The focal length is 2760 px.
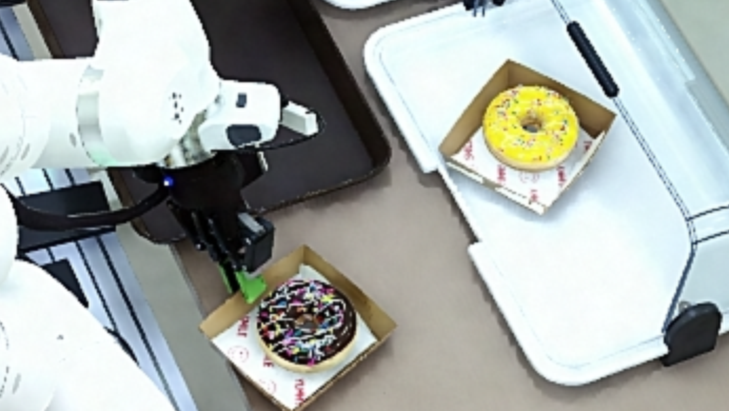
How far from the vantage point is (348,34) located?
2862mm

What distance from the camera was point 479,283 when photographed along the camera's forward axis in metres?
2.693

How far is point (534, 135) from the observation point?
9.011 feet

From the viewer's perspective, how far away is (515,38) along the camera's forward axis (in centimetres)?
286.5

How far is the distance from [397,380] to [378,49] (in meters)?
0.379

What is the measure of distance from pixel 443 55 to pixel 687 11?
130.4 cm

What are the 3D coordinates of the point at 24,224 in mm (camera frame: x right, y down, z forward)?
(-297, 16, 2420)

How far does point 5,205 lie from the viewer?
2035mm

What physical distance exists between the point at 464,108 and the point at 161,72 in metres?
0.507

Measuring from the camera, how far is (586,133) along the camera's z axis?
279.5 centimetres

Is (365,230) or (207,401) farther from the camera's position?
(207,401)

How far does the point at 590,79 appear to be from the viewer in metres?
2.840

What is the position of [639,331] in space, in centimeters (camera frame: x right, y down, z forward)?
(26.6, 12.2, 266.4)

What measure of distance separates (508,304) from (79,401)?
52.6 centimetres

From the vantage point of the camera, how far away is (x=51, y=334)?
223.1 centimetres

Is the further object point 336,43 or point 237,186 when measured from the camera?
point 336,43
